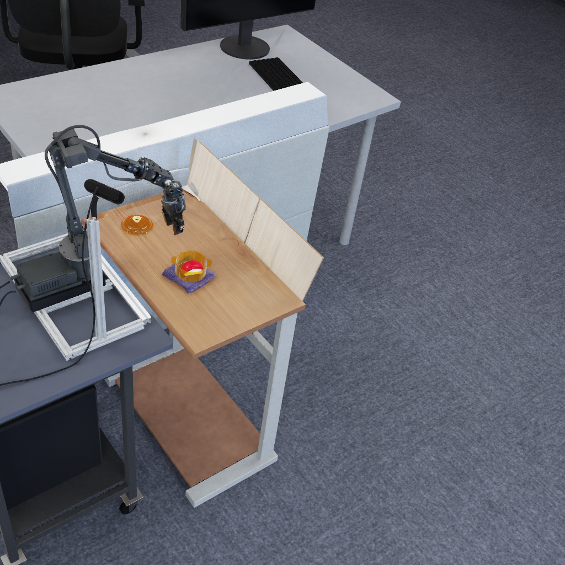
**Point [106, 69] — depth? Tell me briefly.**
Point [106, 69] lies at roughly 279 centimeters from the camera.

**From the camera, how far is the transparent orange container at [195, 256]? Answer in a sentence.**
The transparent orange container at [195, 256] sits 201 centimeters from the camera.

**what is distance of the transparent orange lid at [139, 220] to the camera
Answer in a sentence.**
The depth at the transparent orange lid at [139, 220] is 212 centimeters.

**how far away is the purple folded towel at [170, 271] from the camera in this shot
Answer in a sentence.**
The purple folded towel at [170, 271] sits 199 centimeters from the camera.

